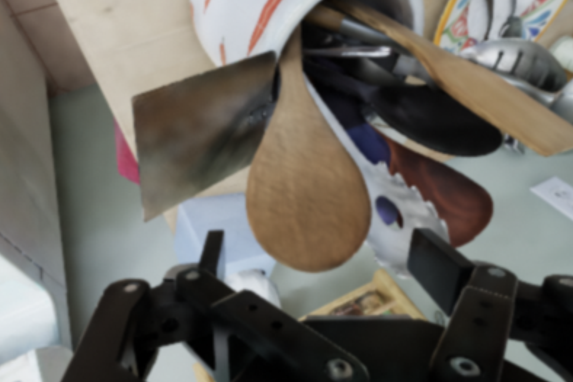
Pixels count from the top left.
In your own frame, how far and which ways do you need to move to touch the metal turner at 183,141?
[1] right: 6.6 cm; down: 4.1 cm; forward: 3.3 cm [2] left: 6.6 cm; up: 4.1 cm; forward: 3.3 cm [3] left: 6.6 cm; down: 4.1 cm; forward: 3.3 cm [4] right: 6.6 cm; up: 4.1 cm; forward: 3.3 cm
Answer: [2]
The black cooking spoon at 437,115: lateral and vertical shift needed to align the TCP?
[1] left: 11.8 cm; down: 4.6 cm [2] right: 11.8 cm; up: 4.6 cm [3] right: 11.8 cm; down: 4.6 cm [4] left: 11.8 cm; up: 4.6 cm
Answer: [2]
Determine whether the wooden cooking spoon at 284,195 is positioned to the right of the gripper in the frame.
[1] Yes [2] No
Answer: [2]
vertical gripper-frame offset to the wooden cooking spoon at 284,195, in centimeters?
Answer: Up: 1.5 cm
